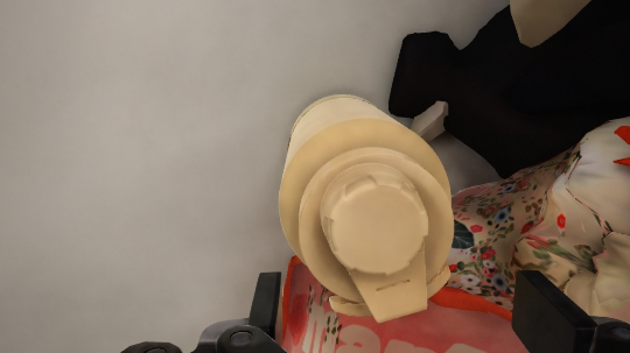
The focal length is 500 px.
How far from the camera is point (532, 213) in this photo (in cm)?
32.9

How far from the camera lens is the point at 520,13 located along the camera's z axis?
0.937 feet

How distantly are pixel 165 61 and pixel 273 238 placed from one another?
0.183 meters

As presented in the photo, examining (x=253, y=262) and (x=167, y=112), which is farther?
(x=253, y=262)

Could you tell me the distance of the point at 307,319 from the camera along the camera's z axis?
0.431 meters

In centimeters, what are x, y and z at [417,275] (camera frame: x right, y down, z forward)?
(4.4, 4.3, 21.2)

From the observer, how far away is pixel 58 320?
47.6cm

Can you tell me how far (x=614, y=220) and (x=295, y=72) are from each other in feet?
0.871

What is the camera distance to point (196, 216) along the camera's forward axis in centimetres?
45.5

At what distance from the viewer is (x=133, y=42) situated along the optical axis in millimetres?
420

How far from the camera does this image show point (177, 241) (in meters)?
0.461

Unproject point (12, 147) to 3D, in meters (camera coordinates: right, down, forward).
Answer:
(-0.263, -0.025, 0.438)

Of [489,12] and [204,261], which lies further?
[204,261]

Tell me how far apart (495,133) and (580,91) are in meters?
0.066

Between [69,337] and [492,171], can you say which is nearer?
[492,171]

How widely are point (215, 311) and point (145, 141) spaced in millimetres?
173

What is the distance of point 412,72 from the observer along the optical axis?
40.3 centimetres
